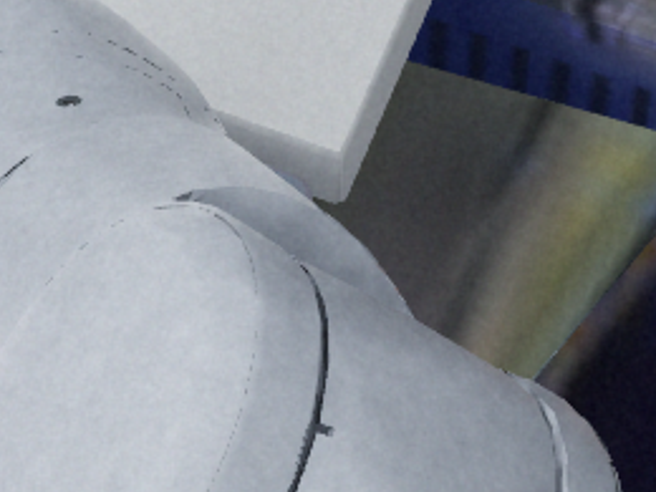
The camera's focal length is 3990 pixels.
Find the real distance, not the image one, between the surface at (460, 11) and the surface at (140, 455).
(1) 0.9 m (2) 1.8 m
1
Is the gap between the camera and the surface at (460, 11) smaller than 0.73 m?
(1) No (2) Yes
1
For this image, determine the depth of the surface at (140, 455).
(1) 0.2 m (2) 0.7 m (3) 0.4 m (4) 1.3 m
2
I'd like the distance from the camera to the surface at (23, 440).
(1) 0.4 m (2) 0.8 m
2
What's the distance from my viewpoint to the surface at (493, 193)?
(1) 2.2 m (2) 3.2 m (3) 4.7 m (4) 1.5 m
4
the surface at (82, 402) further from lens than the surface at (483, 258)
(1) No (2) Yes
1
